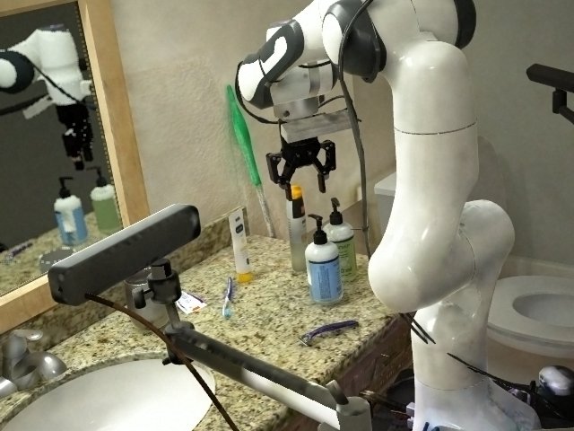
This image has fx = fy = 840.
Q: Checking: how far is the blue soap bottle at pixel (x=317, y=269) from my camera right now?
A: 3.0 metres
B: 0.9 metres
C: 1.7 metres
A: C: 1.7 metres
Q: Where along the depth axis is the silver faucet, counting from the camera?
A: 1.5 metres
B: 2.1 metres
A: A: 1.5 metres
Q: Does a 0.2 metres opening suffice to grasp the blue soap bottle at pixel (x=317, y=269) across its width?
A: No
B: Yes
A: B: Yes
